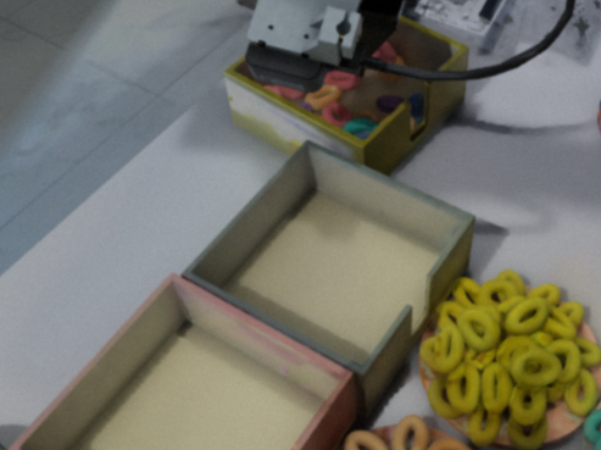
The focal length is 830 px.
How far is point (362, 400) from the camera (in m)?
0.424
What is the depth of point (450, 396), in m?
0.424
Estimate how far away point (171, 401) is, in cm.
43.4
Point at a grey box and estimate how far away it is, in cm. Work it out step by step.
Position in the image: (357, 284)
Endpoints: (258, 191), (427, 323)
Span in the image = √((427 − 258)² + (323 − 191)²) = 214 px
Real span ≈ 12.3 cm
Depth = focal length × real span / span in the image = 830 × 12.3 / 214 = 47.7 cm
